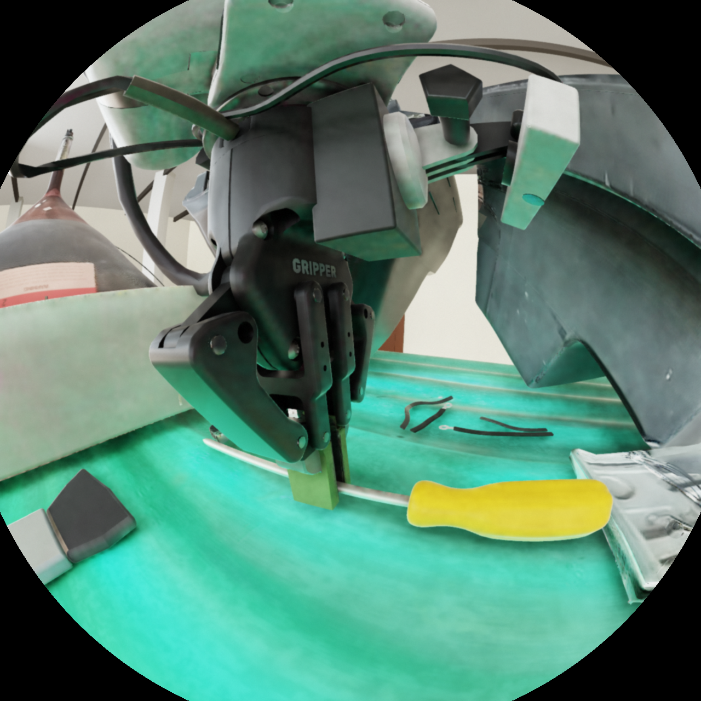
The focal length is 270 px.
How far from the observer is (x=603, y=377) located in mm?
384

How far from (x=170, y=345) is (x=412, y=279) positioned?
0.449m

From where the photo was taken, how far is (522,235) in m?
0.237

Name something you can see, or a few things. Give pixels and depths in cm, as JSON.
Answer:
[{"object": "yellow handled screwdriver", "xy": [489, 513], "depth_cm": 8.5}]

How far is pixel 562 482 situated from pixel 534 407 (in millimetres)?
250

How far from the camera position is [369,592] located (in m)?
0.075

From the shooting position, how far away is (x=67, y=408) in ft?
0.338

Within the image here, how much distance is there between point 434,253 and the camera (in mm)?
481

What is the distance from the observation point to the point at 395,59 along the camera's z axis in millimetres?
50

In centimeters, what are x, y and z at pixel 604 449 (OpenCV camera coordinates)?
(24.1, 9.4, 15.7)

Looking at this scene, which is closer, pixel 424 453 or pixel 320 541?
pixel 320 541

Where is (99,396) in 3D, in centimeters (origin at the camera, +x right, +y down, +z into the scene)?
(-17.8, 3.3, 12.6)

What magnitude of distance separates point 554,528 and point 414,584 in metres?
0.063

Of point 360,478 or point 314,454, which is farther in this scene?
point 360,478

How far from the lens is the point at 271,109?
0.065 meters

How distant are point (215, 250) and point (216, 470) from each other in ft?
1.290

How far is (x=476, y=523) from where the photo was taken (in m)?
0.087

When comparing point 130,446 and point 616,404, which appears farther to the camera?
point 616,404
